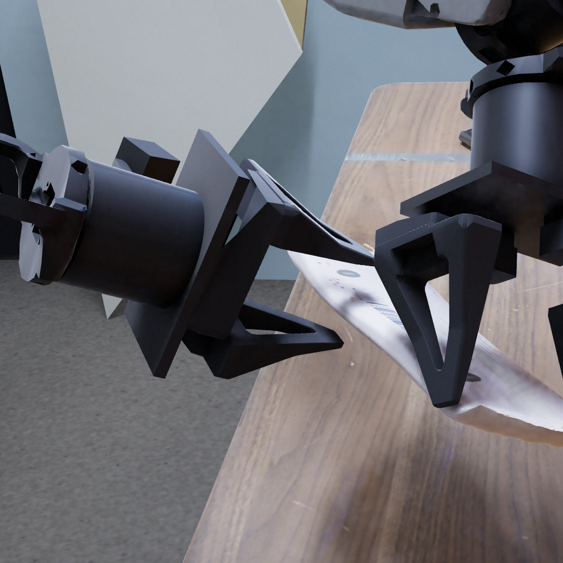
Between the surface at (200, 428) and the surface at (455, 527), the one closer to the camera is the surface at (455, 527).
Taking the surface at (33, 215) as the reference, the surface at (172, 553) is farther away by 1.465 metres.
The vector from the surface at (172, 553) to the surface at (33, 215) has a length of 1.545 metres.
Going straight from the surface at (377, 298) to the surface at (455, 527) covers 0.155 metres.
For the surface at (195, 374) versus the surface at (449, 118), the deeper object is the surface at (195, 374).
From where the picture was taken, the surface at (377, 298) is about 0.579 metres away.
